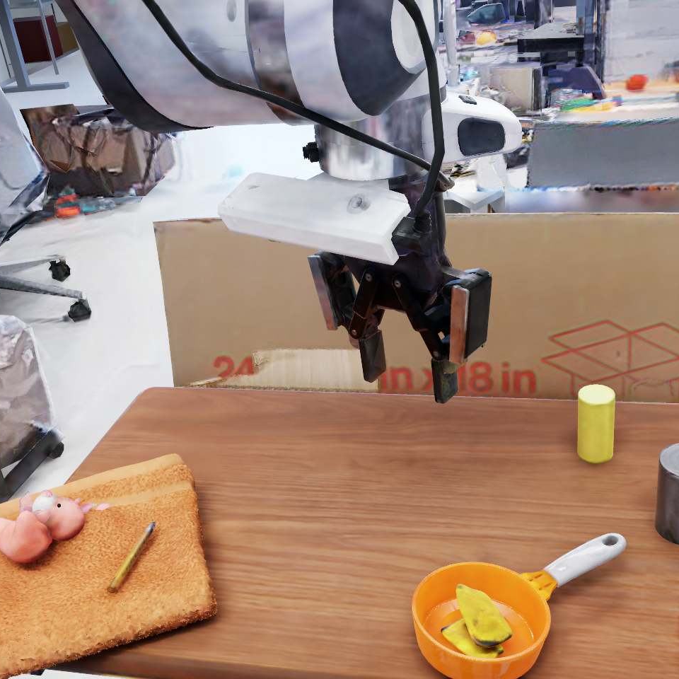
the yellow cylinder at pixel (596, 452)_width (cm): 2.9
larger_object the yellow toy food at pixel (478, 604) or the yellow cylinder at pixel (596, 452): yellow cylinder
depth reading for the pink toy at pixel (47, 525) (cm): 66.7
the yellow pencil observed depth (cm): 65.3
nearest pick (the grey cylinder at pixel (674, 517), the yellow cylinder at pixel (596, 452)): grey cylinder
